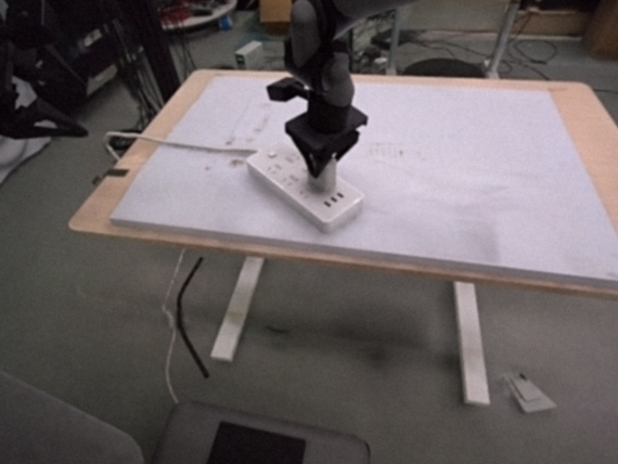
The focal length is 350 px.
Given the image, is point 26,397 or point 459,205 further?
point 459,205

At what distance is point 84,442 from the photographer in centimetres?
13.4

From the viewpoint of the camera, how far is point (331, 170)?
529 mm

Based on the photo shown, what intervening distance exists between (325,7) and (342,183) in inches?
11.47

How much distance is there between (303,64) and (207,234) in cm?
31.6

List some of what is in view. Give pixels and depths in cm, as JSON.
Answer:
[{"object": "white wall charger", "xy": [323, 181], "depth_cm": 54.1}, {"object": "white power strip", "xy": [286, 178], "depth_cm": 58.6}]

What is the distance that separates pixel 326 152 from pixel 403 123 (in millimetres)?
337

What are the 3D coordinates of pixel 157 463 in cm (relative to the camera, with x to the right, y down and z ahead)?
(-32.6, 49.6, 77.0)

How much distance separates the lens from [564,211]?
1.805 ft

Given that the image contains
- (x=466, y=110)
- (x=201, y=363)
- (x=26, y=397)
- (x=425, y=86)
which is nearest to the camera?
(x=26, y=397)

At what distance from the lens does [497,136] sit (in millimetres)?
681

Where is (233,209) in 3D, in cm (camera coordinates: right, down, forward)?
(-12.6, -3.8, 58.6)

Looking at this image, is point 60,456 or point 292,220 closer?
point 60,456

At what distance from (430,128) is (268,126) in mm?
334

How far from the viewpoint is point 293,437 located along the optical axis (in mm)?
785

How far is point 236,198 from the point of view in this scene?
603 millimetres

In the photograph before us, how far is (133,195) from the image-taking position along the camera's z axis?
62.0 centimetres

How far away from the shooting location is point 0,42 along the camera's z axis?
14.27 inches
